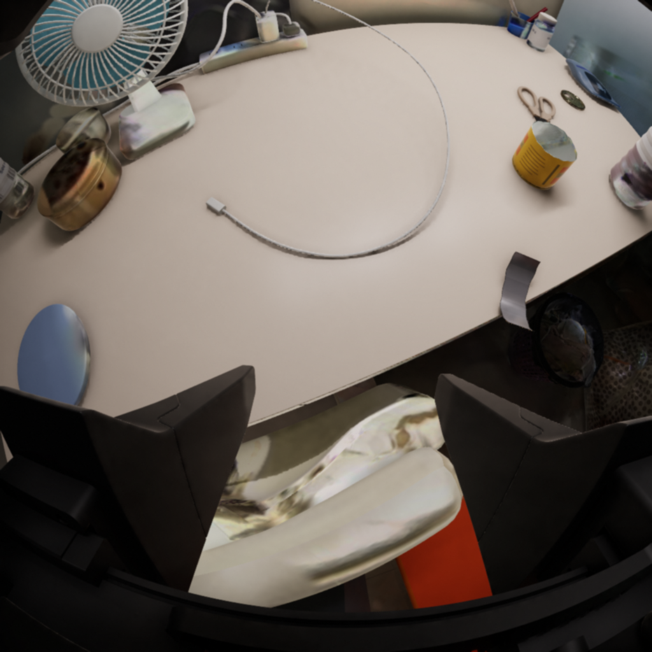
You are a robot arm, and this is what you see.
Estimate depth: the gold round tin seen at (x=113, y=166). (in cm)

roughly 31.1 cm

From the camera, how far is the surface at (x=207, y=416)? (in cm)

roughly 7.0 cm

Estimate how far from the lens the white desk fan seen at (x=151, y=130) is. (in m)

roughly 0.324 m

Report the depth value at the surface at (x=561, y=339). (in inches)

roughly 29.4 in

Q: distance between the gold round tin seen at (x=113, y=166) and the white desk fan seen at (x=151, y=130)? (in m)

roughly 0.069 m

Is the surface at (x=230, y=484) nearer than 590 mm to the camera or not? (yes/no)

yes

